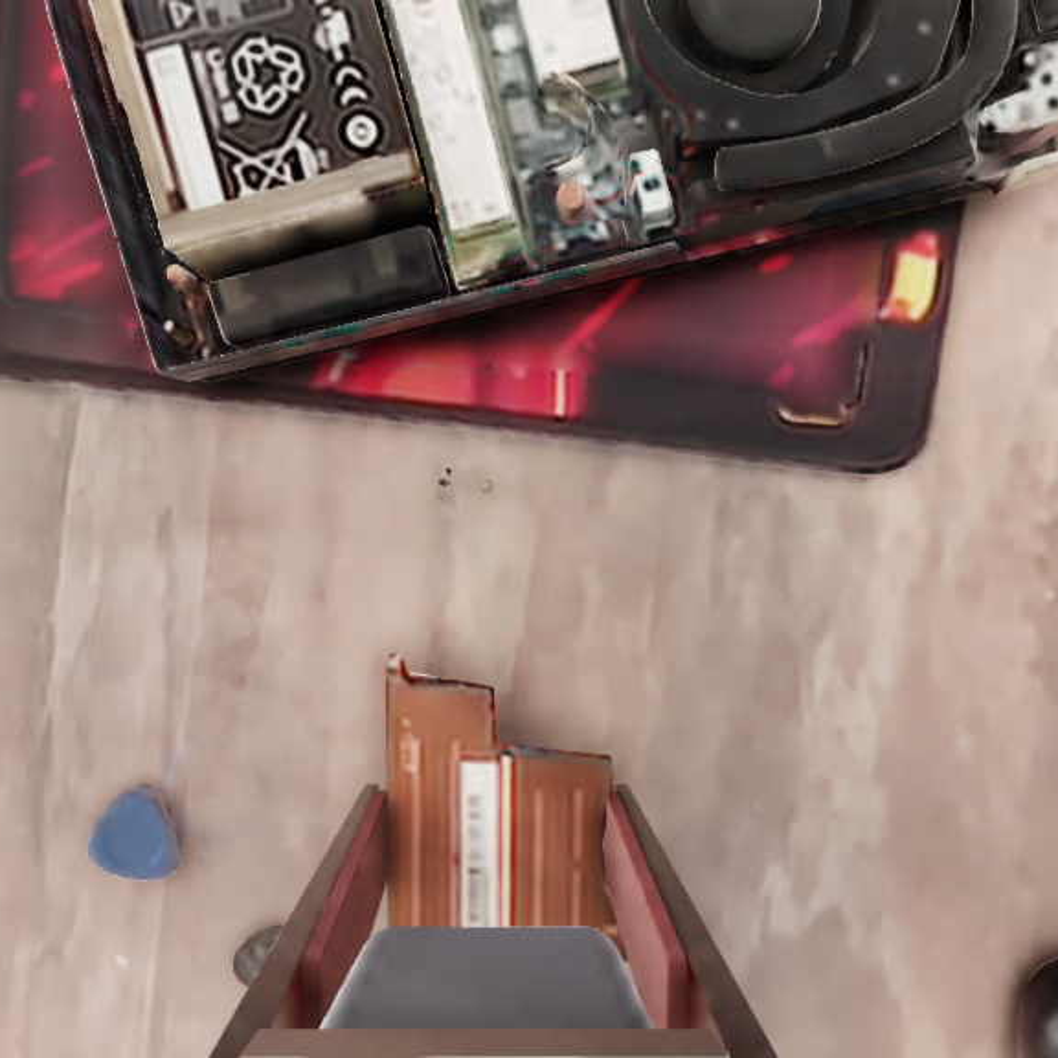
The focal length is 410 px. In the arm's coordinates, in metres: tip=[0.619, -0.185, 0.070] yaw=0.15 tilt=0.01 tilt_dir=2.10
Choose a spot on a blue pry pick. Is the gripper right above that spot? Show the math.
Blue pry pick: at (138, 832)
Going straight down, the gripper lands at: (497, 773)
Gap right in the picture: about -0.115 m
Gap up in the picture: about -0.019 m
Picture right, in the arm's axes = (cos(yaw), sin(yaw)) = (cos(0.15), sin(0.15)) = (0.989, 0.149)
Picture up, in the arm's axes = (-sin(yaw), cos(yaw)) = (-0.149, 0.989)
Move = gap right * picture right + gap up * picture up = -0.115 * (0.989, 0.149) + (-0.019) * (-0.149, 0.989) = (-0.111, -0.036) m
Target = tip + move = (0.619, -0.185) + (-0.111, -0.036) = (0.508, -0.221) m
Length of the move = sqrt((-0.111)^2 + (-0.036)^2) = 0.117 m
Lined up (within 0.02 m)? 0.117 >= 0.02, so no
